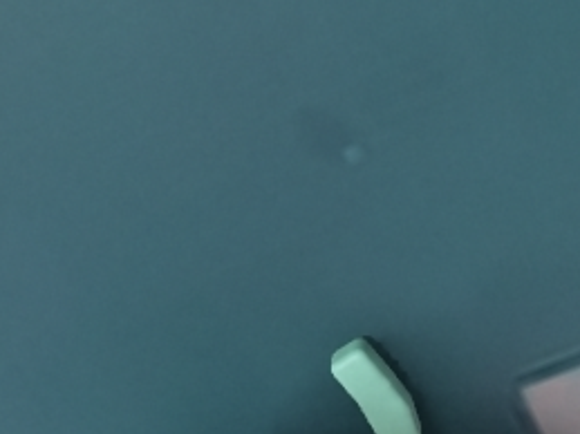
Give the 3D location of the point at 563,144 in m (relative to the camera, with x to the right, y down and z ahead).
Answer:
(0.032, -0.009, 0.135)

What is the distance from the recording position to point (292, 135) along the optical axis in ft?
0.450

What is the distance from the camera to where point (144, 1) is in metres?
0.133

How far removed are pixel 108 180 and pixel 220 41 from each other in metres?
0.023

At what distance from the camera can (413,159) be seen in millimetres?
137

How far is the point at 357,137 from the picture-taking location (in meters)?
0.136

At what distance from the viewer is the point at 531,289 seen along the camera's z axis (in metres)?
0.142

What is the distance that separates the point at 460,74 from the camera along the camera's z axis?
0.435 ft

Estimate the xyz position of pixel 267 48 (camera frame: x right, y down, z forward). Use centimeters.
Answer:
(-0.3, -2.0, 13.3)

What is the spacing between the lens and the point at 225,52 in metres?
0.134

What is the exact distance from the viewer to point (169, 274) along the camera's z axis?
0.145 metres

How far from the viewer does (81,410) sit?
0.154 metres

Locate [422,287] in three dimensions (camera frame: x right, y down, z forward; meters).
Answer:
(0.017, 0.009, 0.143)
